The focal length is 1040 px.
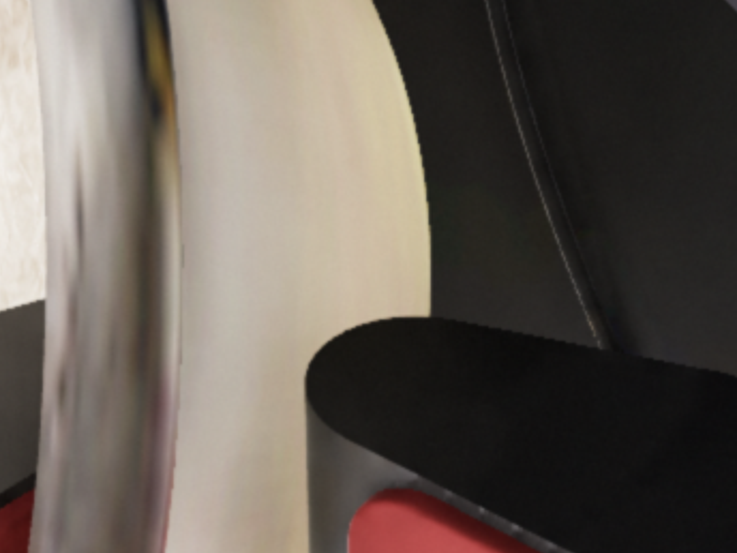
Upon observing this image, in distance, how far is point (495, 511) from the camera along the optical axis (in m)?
0.095

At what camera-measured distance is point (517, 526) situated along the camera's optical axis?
0.307 feet

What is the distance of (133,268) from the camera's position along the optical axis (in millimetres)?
84

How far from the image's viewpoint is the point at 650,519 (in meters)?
0.094

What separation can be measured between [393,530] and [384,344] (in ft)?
0.078

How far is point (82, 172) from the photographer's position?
0.284 feet

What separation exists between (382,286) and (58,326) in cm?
5.4

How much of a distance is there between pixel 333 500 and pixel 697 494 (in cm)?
3.6

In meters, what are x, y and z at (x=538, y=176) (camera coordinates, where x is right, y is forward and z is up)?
(0.032, 0.197, 0.019)

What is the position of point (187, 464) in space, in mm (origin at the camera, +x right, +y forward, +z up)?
(-19, 111, -20)

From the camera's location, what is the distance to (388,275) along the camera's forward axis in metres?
0.135

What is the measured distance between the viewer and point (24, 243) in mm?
216

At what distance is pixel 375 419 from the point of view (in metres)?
0.106

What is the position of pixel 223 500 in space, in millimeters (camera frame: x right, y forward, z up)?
(-16, 116, -25)

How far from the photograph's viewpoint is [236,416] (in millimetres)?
114

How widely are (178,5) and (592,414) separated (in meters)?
0.062
